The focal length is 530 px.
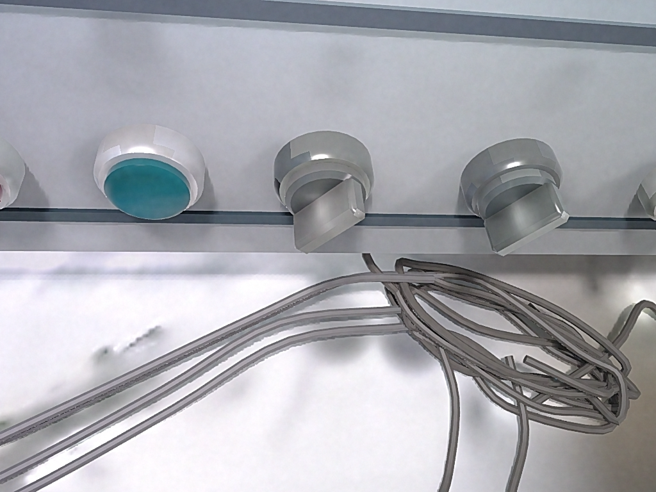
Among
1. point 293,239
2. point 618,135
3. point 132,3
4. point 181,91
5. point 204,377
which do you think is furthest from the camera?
point 204,377

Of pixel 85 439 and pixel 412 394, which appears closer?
pixel 85 439

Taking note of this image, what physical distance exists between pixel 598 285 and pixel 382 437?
130 mm

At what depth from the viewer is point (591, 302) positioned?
252mm

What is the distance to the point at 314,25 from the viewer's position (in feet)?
0.40

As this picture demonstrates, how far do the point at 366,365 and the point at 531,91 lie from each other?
0.13m

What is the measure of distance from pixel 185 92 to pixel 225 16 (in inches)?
0.96

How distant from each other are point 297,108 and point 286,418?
124mm

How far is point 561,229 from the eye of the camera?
19.3 cm

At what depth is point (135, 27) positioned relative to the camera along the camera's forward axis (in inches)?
4.65

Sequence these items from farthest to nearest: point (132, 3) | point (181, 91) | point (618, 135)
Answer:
point (618, 135)
point (181, 91)
point (132, 3)

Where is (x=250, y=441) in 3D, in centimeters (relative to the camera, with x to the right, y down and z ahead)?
(-2.9, 7.4, 20.3)

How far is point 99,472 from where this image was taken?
19.1 cm

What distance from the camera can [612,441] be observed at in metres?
0.22

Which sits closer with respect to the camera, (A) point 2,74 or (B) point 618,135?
(A) point 2,74

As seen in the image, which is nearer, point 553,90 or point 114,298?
point 553,90

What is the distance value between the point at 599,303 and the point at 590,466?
0.07 metres

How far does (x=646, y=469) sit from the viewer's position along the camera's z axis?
218 mm

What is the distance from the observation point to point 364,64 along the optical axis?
0.427 feet

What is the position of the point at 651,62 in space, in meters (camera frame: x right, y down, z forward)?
(0.082, -0.047, 0.136)

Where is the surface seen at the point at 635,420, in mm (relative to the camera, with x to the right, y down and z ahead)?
(131, 74, 228)

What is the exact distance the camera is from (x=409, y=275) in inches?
8.66

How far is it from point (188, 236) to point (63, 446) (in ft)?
0.29
